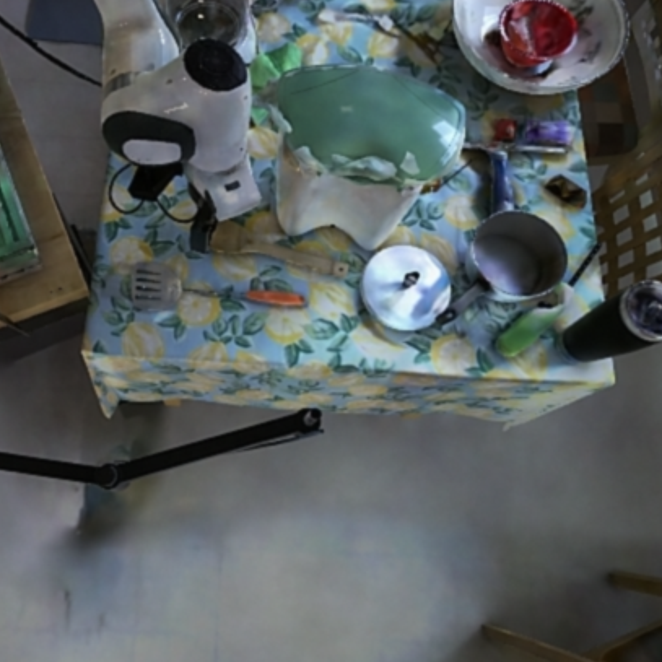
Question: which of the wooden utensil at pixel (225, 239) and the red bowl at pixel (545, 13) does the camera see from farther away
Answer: The red bowl.

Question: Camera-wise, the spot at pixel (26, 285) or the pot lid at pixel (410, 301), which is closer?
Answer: The spot at pixel (26, 285).

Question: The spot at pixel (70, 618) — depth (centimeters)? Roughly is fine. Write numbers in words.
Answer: One hundred twenty-six centimetres.

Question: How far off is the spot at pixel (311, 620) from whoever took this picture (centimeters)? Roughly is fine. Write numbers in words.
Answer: One hundred forty-one centimetres.

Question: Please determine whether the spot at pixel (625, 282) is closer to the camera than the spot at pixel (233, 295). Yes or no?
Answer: No.

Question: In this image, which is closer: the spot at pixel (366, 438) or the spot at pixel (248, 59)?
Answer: The spot at pixel (248, 59).

